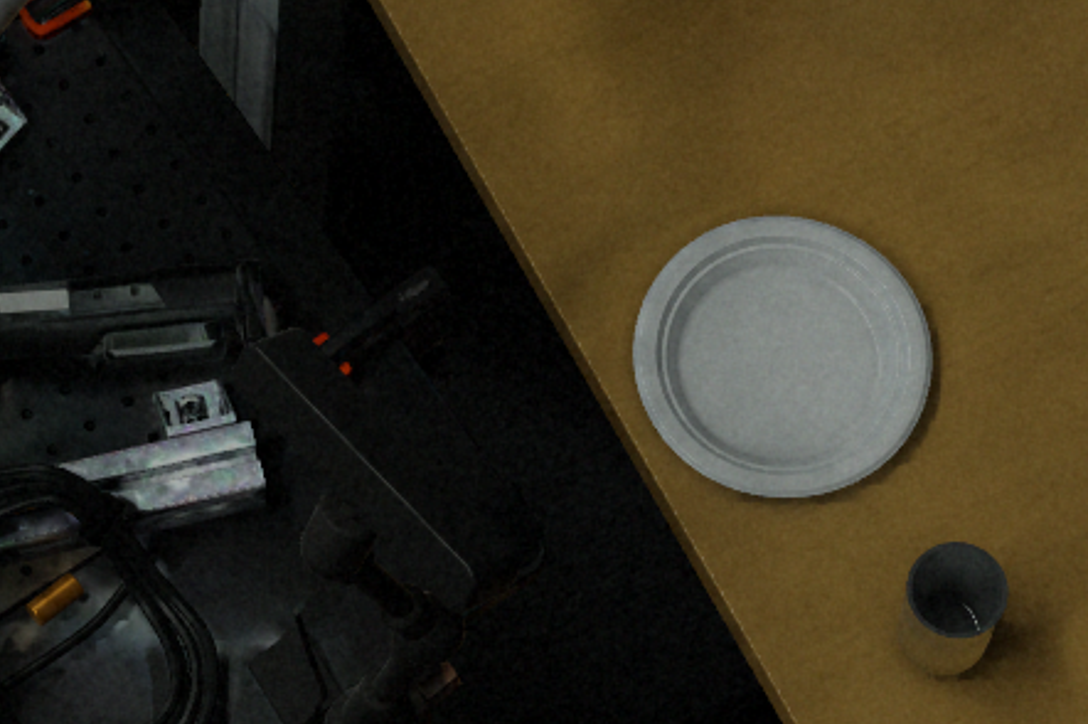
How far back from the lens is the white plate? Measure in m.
3.97 m
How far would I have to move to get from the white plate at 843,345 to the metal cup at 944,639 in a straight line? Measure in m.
0.22 m
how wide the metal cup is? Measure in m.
0.05 m
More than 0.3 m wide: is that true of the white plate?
No
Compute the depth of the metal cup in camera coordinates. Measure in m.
3.84 m
